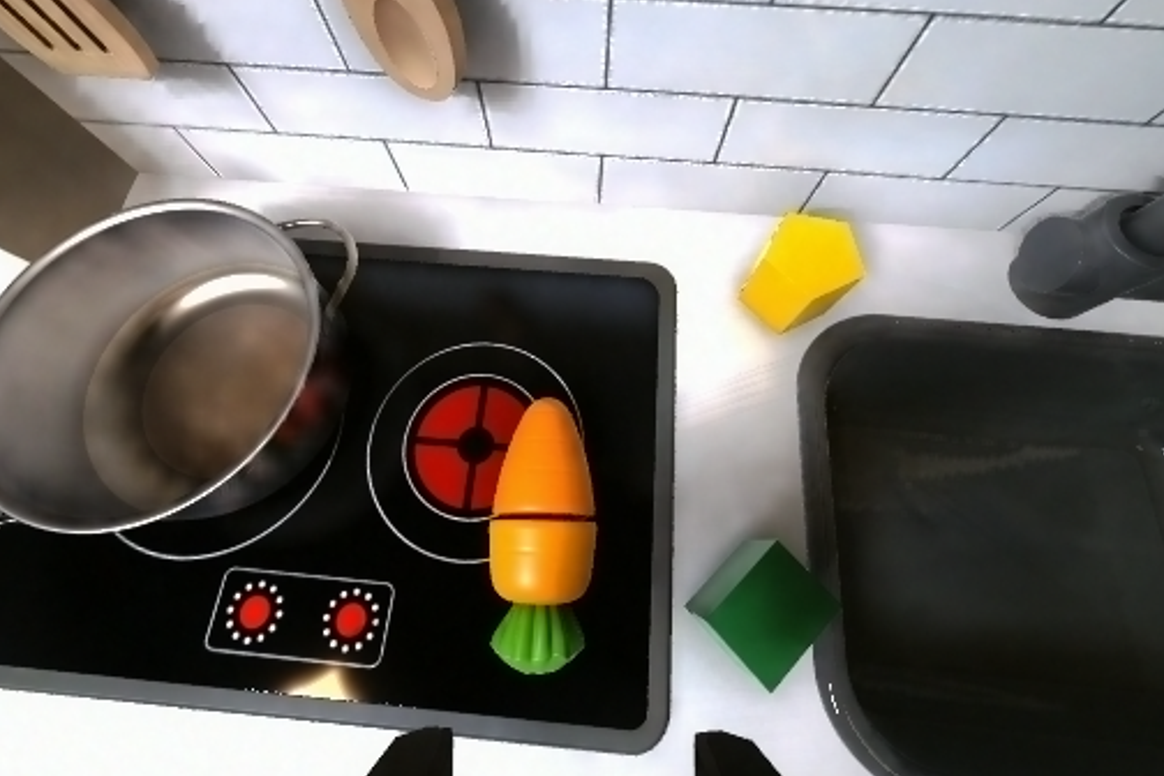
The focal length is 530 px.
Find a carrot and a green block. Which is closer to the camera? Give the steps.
Carrot: at (543, 433), depth ≈ 19.1 cm
Green block: at (758, 617), depth ≈ 16.7 cm
Comparison: 16.7 < 19.1
Closer: green block
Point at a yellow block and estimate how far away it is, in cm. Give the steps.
Position in the image: (781, 273)
Opposite edges: (759, 318), (846, 221)
Size in pixels = √((846 − 759)² + (318 − 221)²) = 130 px
Real size ≈ 5.3 cm
Depth = focal length × real size / size in pixels = 530 × 5.3 / 130 = 21.6 cm
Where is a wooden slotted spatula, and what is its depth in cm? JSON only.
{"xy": [65, 35], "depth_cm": 17.4}
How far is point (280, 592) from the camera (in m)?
0.20
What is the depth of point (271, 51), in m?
0.20
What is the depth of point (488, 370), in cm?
23.4
